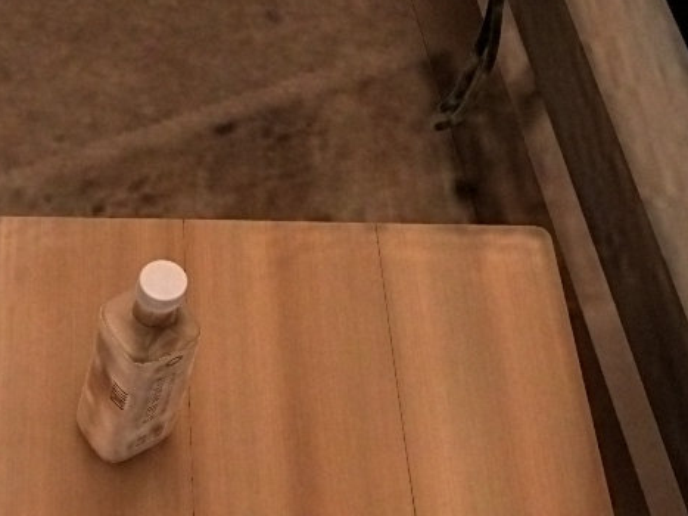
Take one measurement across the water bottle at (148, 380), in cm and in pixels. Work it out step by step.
Actual span ≈ 6.8 cm
Edges: (90, 366), (185, 390)
Apparent span = √((185 − 90)² + (390 − 366)²) = 98 px
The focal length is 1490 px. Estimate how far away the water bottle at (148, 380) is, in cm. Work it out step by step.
Depth = focal length × actual span / apparent span = 1490 × 6.8 / 98 = 103.4 cm
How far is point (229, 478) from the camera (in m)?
1.069
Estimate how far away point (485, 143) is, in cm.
188.7
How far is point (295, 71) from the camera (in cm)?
193.1
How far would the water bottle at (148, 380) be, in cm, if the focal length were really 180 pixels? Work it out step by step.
Depth = focal length × actual span / apparent span = 180 × 6.8 / 98 = 12.5 cm
